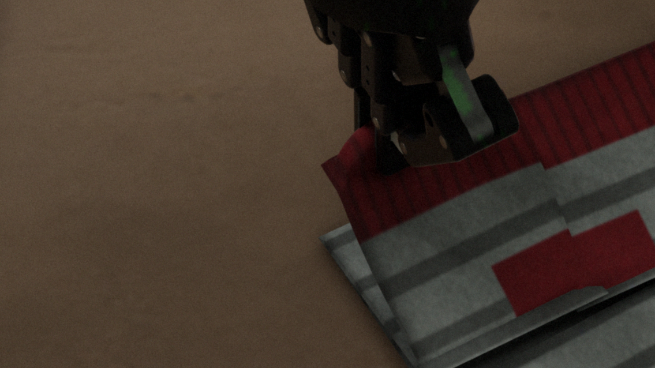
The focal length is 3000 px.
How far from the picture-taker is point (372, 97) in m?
1.088

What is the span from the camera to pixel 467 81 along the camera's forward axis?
3.446 feet

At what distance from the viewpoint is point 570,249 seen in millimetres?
1172

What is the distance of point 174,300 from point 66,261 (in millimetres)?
48

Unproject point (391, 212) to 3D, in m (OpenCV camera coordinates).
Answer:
(0.025, 0.011, 1.158)

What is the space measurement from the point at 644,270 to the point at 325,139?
150 mm

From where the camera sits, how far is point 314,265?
3.960ft

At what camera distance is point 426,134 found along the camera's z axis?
1.072 meters

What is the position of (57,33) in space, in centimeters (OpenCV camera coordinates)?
(-11.5, -6.4, 127.4)

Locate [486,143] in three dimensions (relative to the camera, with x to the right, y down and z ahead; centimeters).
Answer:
(5.6, -1.4, 105.2)

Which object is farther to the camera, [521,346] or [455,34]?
[521,346]

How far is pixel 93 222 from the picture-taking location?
1.221 metres

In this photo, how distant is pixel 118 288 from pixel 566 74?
0.692 feet

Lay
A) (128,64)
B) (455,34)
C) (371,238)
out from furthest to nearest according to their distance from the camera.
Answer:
(128,64) > (371,238) > (455,34)

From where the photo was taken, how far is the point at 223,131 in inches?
48.98

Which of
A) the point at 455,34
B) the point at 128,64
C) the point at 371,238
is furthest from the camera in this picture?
the point at 128,64

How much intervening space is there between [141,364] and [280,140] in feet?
0.391

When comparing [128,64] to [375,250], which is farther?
[128,64]

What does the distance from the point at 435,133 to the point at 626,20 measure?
0.238m

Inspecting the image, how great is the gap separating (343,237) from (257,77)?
0.092 metres

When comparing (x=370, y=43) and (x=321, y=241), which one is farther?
(x=321, y=241)

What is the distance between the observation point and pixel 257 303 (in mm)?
1198

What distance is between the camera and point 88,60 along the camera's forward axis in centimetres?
126.6
